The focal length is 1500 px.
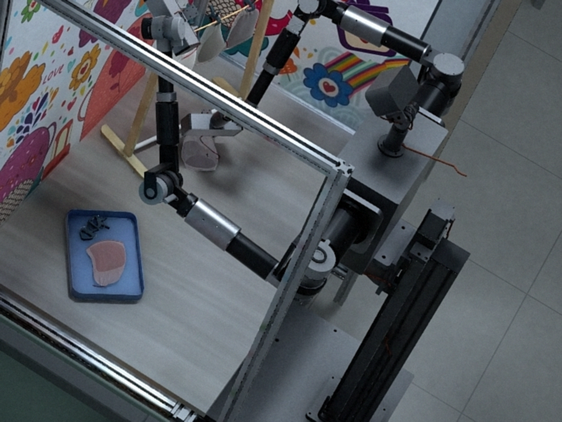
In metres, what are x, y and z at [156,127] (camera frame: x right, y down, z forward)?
(-0.284, -0.192, 3.428)

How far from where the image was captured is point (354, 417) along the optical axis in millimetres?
4077

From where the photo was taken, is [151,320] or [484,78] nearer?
[151,320]

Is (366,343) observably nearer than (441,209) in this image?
No

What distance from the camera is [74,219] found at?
12.930ft

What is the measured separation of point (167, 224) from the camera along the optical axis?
4.018 metres

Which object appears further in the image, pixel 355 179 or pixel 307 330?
pixel 307 330

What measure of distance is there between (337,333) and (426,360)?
60.9 centimetres

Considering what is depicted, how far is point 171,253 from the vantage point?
3961 millimetres

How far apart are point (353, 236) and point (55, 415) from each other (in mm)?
1059

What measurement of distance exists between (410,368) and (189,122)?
51.85 inches

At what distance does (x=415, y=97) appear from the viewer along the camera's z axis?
12.254ft

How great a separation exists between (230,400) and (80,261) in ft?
2.072

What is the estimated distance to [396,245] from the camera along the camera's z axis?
3715 mm

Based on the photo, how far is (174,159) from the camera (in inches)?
135.67

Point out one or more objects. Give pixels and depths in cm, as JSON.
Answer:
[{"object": "blue tray", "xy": [129, 278], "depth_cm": 387.1}, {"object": "wooden clothesline stand", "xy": [106, 132], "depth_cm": 414.3}, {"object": "gray fabric pouch", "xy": [216, 45], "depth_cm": 398.5}, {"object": "greyish-pink fabric pouch", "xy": [203, 157], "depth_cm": 418.1}, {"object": "pale fabric pouch", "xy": [244, 31], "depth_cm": 404.6}, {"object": "pink fabric pouch", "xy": [108, 270], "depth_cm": 384.8}]

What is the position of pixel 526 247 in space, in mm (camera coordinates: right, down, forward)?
(878, 132, 5357)

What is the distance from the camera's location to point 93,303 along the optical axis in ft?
12.452
